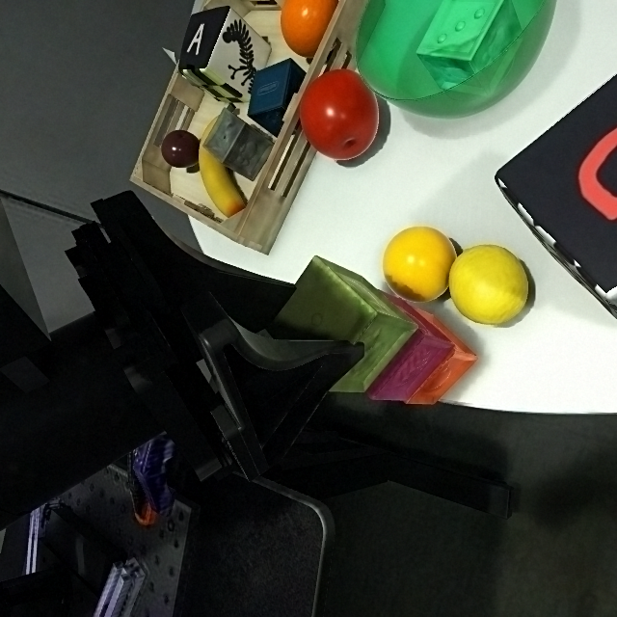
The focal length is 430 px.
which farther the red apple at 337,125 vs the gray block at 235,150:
The gray block.
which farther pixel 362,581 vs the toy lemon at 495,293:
Pixel 362,581.
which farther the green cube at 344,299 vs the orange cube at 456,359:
The orange cube.
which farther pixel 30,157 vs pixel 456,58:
Pixel 30,157.
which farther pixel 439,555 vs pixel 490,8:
Pixel 439,555.
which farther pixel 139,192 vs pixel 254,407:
Pixel 139,192.
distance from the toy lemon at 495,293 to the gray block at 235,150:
34.5 centimetres.
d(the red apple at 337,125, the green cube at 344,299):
23.3 centimetres.
